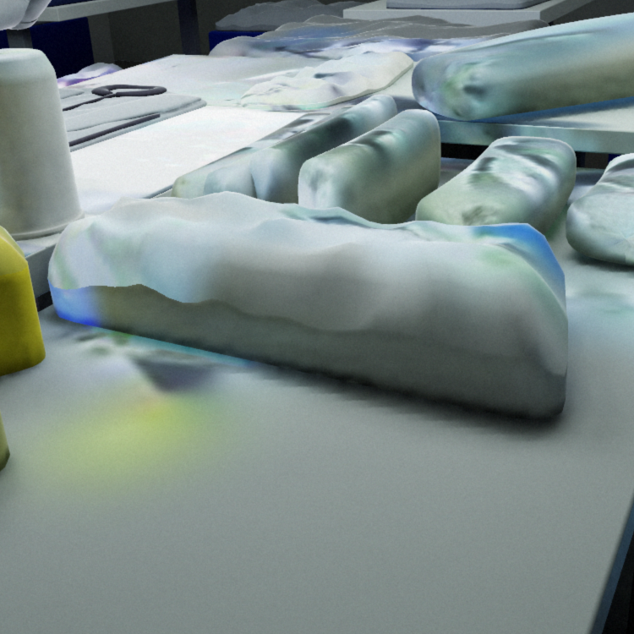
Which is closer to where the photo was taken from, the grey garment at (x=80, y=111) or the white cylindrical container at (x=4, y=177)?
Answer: The white cylindrical container
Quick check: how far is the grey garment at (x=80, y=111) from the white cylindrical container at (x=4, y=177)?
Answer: 0.522 m
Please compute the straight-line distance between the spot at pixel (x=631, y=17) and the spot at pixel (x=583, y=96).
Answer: 0.215 m
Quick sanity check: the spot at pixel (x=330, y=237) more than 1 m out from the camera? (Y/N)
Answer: N
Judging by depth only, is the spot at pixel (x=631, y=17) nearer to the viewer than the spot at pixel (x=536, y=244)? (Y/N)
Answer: N
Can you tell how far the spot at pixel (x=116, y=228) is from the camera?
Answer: 0.776 m
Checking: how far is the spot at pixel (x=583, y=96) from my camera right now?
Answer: 1.201 m
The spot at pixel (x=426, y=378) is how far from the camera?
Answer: 0.630 m
